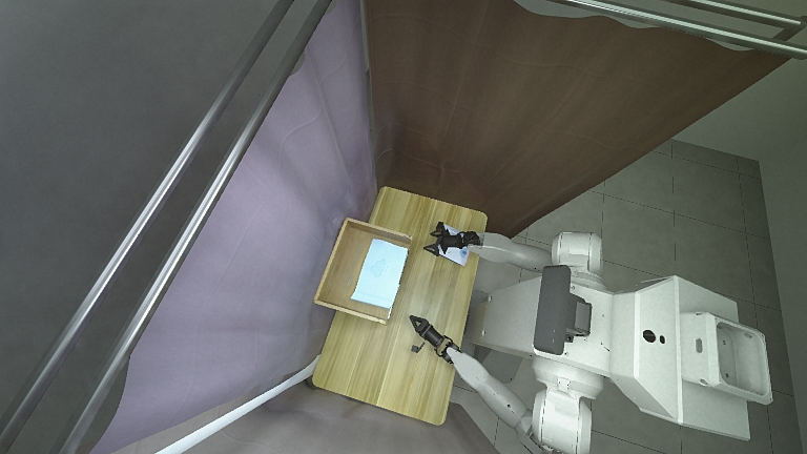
[request] Let me know the length of the light blue album at [377, 260]. In centimetres, please. Just the number.
[reply] 23.8
[request] width of the light blue album at [377, 260] in centimetres? Just the number.
[reply] 14.7
[request] Give me the range from the camera to the light blue album at [377, 260]. In centimetres, please. Just the number.
[reply] 108.6
